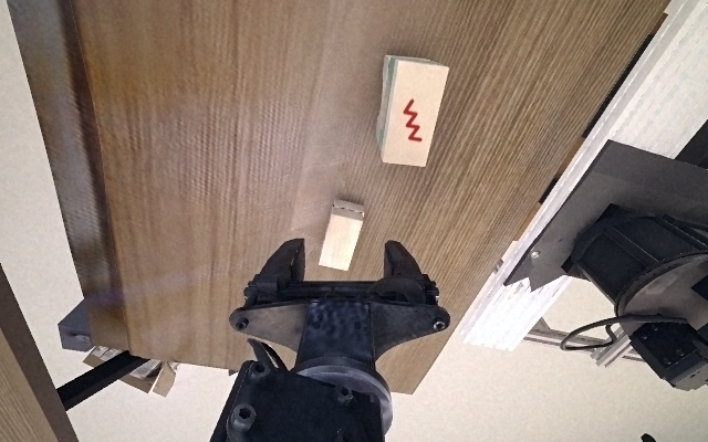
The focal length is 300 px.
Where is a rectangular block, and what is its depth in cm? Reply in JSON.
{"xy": [343, 229], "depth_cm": 27.7}
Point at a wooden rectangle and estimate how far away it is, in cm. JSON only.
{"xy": [408, 88], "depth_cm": 17.6}
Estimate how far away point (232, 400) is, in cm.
7.6
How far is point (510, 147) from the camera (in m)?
0.271
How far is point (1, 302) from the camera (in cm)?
19.3
